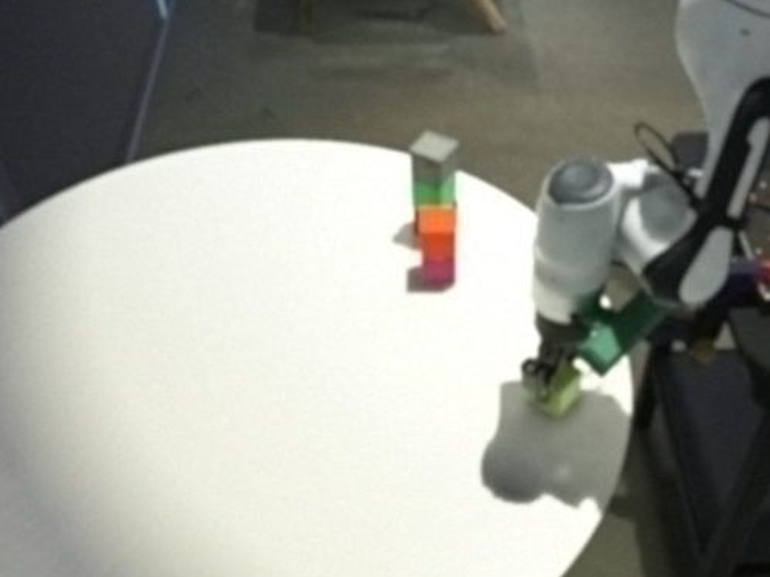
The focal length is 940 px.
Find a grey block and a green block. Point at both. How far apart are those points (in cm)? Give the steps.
Grey block: at (441, 155), depth ≈ 132.8 cm
Green block: at (450, 189), depth ≈ 139.2 cm
Difference across the image ≈ 3.7 cm
Depth difference = 139.2 − 132.8 = 6.4 cm
Straight-line distance = √(difference across the image² + depth difference²) = √(3.7² + 6.4²) = 7.4 cm
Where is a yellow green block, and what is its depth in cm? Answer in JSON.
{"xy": [572, 384], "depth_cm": 121.5}
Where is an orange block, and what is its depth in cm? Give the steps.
Pixel: (442, 237)
Edges: (438, 207), (438, 257)
Size in pixels = 257 − 207 = 50 px
True size ≈ 7.1 cm
Distance = focal length × true size ÷ size in pixels = 940 × 7.1 ÷ 50 = 133.5 cm
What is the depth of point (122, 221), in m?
1.433
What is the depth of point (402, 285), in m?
1.379
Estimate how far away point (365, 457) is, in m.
1.178
